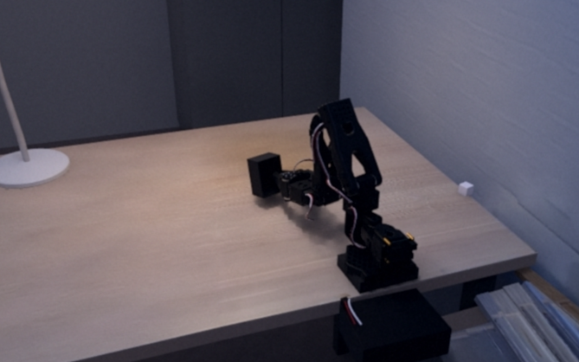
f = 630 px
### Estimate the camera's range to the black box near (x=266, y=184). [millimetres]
1171 millimeters

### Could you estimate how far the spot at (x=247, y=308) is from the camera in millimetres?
893 millimeters

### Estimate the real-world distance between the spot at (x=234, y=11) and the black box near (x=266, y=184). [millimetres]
1805 millimeters

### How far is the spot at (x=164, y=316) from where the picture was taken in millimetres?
878 millimeters

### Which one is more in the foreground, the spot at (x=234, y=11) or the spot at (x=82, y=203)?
The spot at (x=82, y=203)

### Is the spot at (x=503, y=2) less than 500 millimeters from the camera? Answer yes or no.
No

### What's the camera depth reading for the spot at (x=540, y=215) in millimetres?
1087 millimeters

